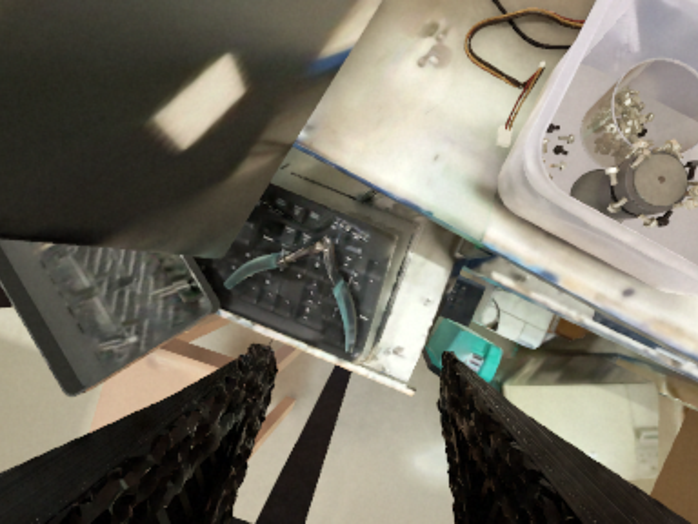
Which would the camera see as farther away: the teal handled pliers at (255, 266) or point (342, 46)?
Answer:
The teal handled pliers at (255, 266).
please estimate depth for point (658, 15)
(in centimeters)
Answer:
Approx. 15.0 centimeters.
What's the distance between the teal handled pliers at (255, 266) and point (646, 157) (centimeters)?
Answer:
Approx. 31.1 centimeters.
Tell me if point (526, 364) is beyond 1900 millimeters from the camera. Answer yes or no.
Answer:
No.
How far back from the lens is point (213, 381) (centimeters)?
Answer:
Approx. 7.0 centimeters.
